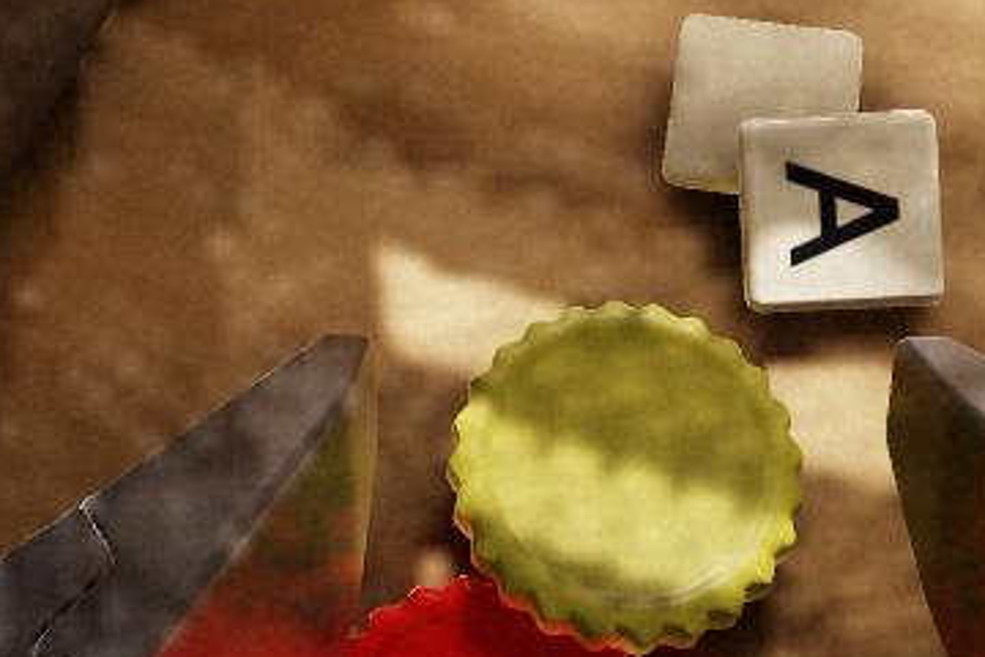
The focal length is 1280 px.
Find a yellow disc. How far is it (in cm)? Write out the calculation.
Pixel: (592, 469)
Opposite edges: (451, 458), (804, 497)
Size in the image = √((804 - 451)² + (497 - 458)²) = 355 px
Actual size ≈ 3.1 cm
Distance = focal length × actual size / size in the image = 1280 × 3.1 / 355 = 11.2 cm
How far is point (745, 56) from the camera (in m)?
0.133
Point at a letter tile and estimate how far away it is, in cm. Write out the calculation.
Pixel: (863, 198)
Opposite edges: (741, 216), (940, 206)
Size in the image = √((940 - 741)² + (216 - 206)²) = 199 px
Actual size ≈ 1.9 cm
Distance = focal length × actual size / size in the image = 1280 × 1.9 / 199 = 12.2 cm
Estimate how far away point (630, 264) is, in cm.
13.0
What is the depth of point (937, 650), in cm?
11.4
